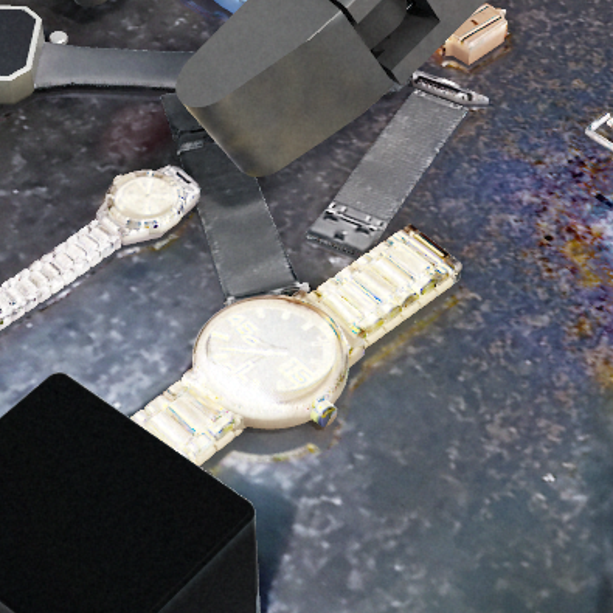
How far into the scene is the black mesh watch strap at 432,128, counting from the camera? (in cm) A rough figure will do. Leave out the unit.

66

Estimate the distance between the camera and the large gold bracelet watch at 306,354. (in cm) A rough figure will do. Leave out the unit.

58

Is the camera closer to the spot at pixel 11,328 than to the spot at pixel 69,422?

No

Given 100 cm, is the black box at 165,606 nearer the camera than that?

Yes

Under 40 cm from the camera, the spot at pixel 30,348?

No

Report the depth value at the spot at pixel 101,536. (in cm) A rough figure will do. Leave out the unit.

47

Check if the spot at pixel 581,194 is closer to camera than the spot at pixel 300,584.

No

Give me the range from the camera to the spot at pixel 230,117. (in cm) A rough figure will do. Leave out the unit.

56

